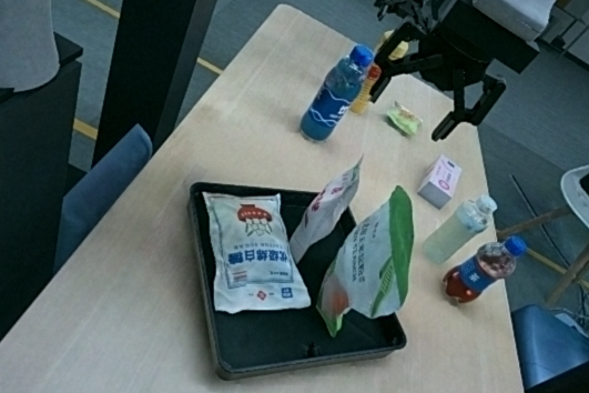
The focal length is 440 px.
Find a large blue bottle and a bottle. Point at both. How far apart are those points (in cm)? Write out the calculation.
Large blue bottle: pixel (329, 110), depth ≈ 85.3 cm
Bottle: pixel (448, 233), depth ≈ 77.9 cm
Gap across the image ≈ 30.7 cm
Depth gap = 85.3 - 77.9 = 7.4 cm
Total distance = √(gap across the image² + depth gap²) = √(30.7² + 7.4²) = 31.6 cm
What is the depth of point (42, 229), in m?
0.73
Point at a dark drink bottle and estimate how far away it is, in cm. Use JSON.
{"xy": [474, 280], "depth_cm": 73.8}
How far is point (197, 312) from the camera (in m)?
0.55
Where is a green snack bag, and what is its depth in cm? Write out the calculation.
Position in the image: (402, 114)
Edges: (390, 108), (416, 128)
Apparent span = √((416 - 390)² + (128 - 108)²) = 33 px
Physical span ≈ 8.3 cm
Distance from the camera = focal length · physical span / apparent span = 440 · 8.3 / 33 = 110.7 cm
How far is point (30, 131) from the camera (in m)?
0.54
